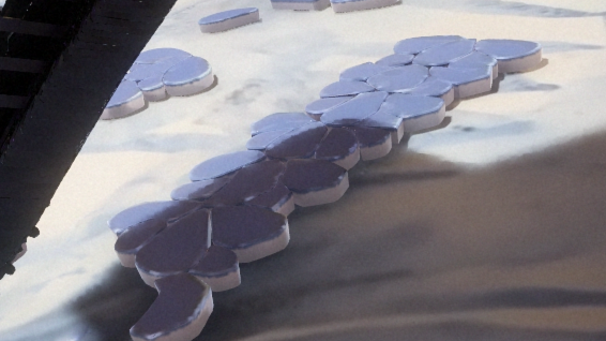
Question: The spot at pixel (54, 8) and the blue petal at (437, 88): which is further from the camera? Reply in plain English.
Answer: The blue petal at (437, 88) sits farther back.

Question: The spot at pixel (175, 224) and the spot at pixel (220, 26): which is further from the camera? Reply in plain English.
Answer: The spot at pixel (220, 26) sits farther back.

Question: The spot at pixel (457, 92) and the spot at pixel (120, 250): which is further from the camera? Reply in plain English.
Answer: The spot at pixel (457, 92) sits farther back.

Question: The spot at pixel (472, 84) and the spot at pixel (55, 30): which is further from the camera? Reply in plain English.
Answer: The spot at pixel (472, 84) sits farther back.

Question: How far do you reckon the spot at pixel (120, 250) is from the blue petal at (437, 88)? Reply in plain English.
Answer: I'd say 80 mm.

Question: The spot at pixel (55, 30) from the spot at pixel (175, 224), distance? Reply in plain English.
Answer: About 59 mm.

